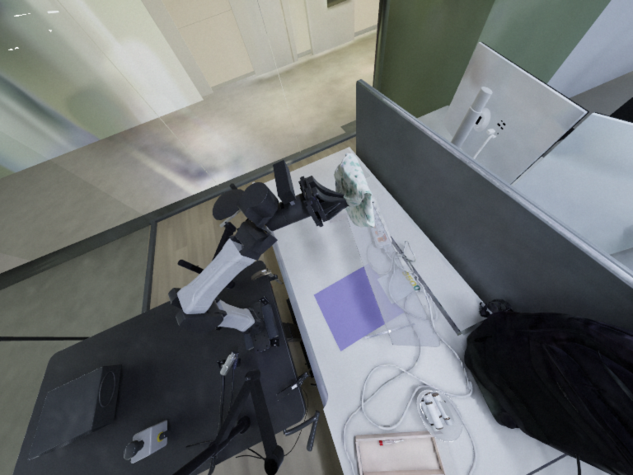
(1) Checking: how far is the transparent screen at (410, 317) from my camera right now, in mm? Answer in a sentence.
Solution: The picture puts the transparent screen at (410, 317) at a depth of 519 mm.
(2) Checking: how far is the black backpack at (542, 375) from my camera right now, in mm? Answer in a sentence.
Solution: The picture puts the black backpack at (542, 375) at a depth of 466 mm.
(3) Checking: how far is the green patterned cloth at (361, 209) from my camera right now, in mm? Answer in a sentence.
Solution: The picture puts the green patterned cloth at (361, 209) at a depth of 455 mm.
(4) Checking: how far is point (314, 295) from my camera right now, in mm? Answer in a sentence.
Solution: The picture puts point (314, 295) at a depth of 887 mm.
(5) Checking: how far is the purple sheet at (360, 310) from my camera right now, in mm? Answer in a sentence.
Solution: The picture puts the purple sheet at (360, 310) at a depth of 823 mm.
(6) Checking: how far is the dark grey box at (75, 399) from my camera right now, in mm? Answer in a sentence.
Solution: The picture puts the dark grey box at (75, 399) at a depth of 741 mm.
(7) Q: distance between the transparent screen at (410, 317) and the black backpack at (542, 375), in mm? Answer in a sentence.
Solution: The 3D distance between the transparent screen at (410, 317) and the black backpack at (542, 375) comes to 336 mm.
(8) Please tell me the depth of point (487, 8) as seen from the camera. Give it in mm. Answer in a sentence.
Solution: The camera sees point (487, 8) at a depth of 987 mm.
